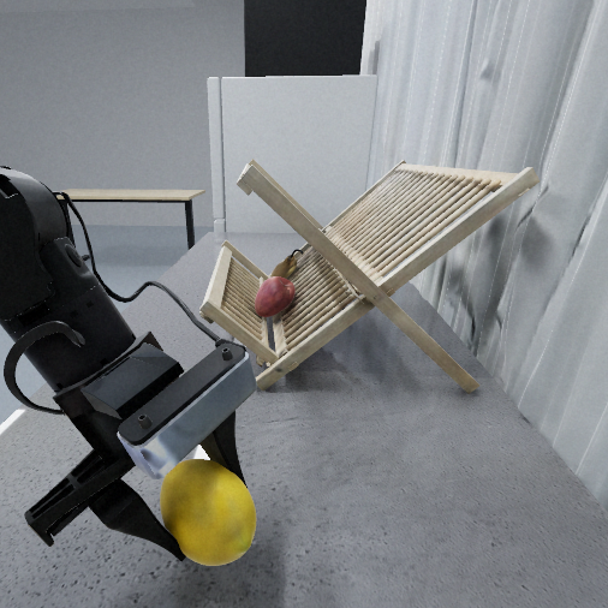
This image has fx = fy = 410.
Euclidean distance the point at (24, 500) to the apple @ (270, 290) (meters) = 0.420
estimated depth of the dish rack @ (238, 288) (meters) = 0.703
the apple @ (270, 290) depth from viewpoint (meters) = 0.637
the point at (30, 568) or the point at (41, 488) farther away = point at (41, 488)
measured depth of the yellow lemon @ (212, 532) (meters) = 0.235
